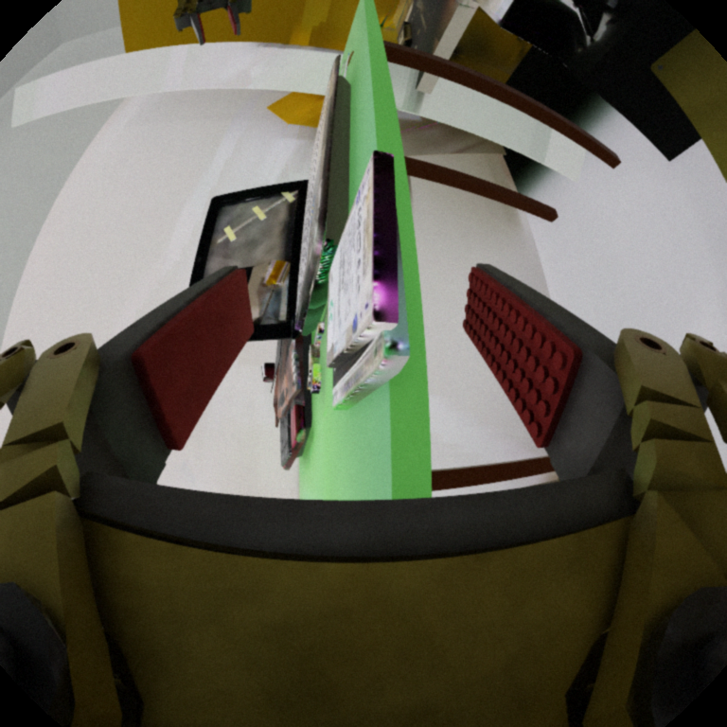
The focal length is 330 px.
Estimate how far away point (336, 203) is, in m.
0.211
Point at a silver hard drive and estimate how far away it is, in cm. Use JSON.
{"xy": [354, 335], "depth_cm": 11.6}
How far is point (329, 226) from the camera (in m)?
0.204
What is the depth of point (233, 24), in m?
0.225
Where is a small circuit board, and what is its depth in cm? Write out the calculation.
Position in the image: (317, 369)
Edge pixels: (313, 393), (317, 324)
Size in the image = sqrt((317 - 313)^2 + (393 - 324)^2) = 69 px
Physical size ≈ 6.7 cm
Distance from the camera = focal length * physical size / size in the image = 330 * 6.7 / 69 = 32.0 cm
